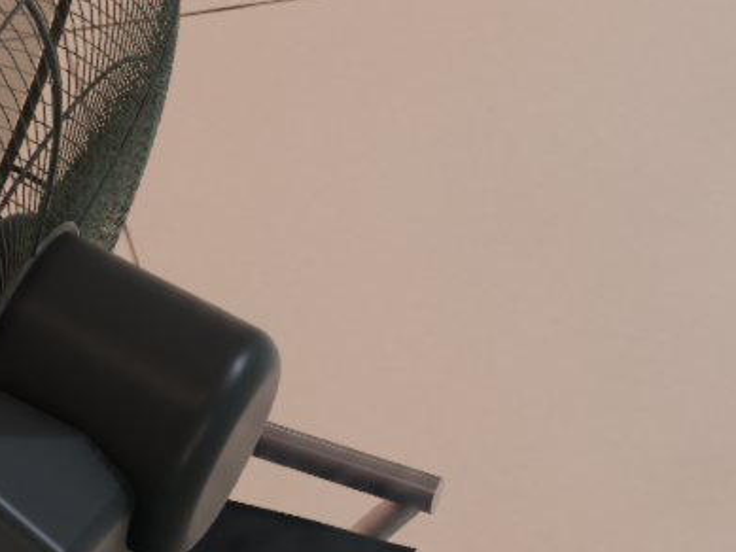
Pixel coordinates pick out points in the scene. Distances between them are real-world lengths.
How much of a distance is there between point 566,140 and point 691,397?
10.02 inches

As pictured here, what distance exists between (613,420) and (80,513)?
1.082 metres

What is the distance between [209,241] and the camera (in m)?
3.424

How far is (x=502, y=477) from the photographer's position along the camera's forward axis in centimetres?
328.7

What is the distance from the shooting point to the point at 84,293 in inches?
92.26

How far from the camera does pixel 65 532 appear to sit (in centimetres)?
227.2

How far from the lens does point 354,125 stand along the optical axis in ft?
11.520

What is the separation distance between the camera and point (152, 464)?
2.322m

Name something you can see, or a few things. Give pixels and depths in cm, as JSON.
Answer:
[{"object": "fan", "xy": [120, 441], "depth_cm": 232.4}]

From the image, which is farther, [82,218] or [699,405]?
[699,405]

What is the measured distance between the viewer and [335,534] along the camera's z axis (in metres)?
2.677

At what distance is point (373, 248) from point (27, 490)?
1.173 m

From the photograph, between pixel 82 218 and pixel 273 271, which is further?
pixel 273 271

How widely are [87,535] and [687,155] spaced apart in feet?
4.237

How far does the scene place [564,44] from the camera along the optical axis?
3581mm

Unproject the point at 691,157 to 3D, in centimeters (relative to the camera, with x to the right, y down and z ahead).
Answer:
(22.7, -8.3, 350.7)

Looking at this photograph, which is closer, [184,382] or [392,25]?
[184,382]

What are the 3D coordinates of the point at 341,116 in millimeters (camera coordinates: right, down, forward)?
(-19, -113, 3517)
